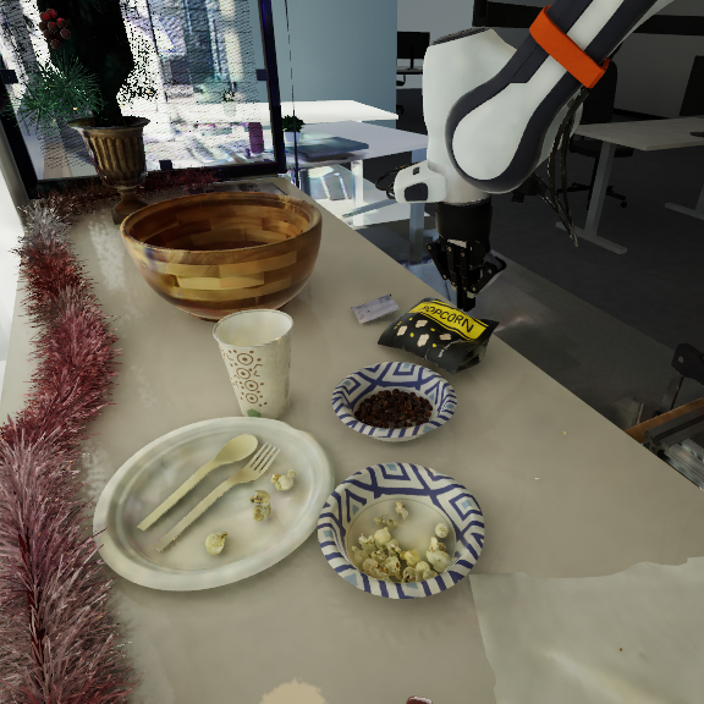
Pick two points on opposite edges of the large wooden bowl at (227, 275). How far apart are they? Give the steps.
True span ≈ 26.6 cm
Endpoints: (138, 271), (321, 235)
Span in the image = √((321 - 138)² + (271 - 235)²) = 187 px
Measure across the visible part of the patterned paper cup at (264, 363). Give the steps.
True span ≈ 7.3 cm
Endpoints: (224, 362), (290, 365)
Span in the image = √((290 - 224)² + (365 - 362)²) = 66 px
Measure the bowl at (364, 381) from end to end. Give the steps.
True span ≈ 14.7 cm
Endpoints: (332, 401), (456, 401)
Span in the image = 456 - 332 = 124 px
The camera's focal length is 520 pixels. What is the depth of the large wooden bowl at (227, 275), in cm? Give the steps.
Distance = focal length × true span / span in the image = 520 × 26.6 / 187 = 74.0 cm
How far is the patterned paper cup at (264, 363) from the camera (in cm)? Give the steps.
Distance = focal length × true span / span in the image = 520 × 7.3 / 66 = 57.5 cm
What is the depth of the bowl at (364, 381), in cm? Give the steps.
Distance = focal length × true span / span in the image = 520 × 14.7 / 124 = 61.6 cm
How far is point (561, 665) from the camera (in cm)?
40.3
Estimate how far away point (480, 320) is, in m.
0.749
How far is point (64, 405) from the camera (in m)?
0.590
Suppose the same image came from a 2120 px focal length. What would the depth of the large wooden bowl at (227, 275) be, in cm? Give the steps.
Distance = focal length × true span / span in the image = 2120 × 26.6 / 187 = 301.6 cm
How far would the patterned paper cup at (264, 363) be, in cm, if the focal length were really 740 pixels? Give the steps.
Distance = focal length × true span / span in the image = 740 × 7.3 / 66 = 81.8 cm
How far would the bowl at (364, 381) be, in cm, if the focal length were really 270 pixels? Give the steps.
Distance = focal length × true span / span in the image = 270 × 14.7 / 124 = 32.0 cm
